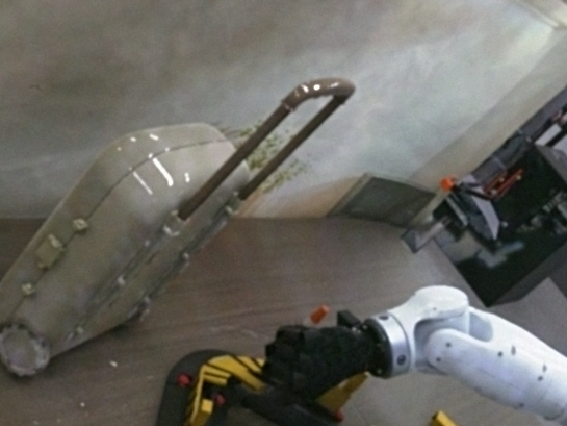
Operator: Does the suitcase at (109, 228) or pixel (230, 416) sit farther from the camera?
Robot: pixel (230, 416)
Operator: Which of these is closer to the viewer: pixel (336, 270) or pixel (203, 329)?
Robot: pixel (203, 329)
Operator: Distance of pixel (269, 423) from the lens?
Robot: 105.2 cm
